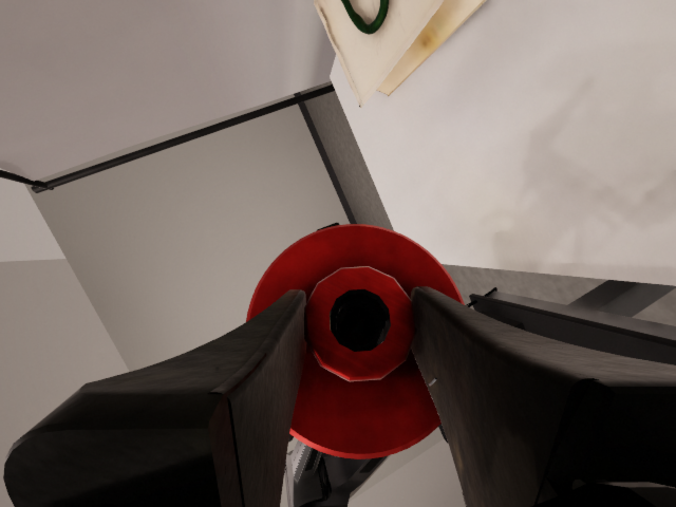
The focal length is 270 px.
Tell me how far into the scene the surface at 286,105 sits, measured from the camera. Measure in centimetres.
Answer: 119.1
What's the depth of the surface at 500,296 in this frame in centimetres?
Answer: 51.4
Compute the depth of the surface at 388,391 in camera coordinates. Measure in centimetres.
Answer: 9.6
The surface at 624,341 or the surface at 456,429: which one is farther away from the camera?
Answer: surface at 624,341
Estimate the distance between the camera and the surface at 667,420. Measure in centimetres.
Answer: 3.2
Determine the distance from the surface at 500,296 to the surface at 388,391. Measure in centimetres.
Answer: 51.0
